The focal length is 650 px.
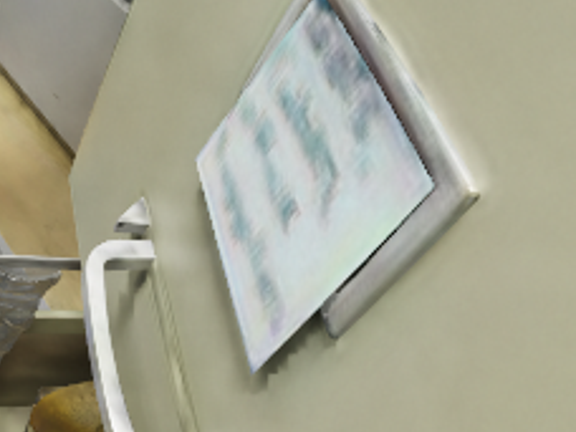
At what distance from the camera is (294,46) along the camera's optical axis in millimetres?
175

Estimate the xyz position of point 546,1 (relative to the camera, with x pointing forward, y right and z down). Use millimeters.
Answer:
(109, 48, -40)

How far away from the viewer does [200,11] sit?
237 millimetres

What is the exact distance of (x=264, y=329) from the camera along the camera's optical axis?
169mm

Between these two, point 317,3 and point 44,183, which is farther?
point 44,183

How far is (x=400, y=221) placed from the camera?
0.135 m

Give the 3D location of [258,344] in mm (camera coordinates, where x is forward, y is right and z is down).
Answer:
(170, -8, 34)

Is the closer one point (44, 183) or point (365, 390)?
point (365, 390)

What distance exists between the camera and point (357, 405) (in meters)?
0.145

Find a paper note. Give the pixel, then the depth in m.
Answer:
(334, 150), 0.156 m

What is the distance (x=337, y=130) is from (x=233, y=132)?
49 millimetres

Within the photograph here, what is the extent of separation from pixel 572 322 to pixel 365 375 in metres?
0.056

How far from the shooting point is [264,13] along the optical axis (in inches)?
7.73

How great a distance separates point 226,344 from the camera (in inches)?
7.90

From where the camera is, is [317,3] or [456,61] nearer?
[456,61]

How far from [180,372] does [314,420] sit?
8.4 centimetres

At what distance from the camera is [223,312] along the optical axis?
0.669ft

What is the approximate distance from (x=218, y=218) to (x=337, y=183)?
54 millimetres
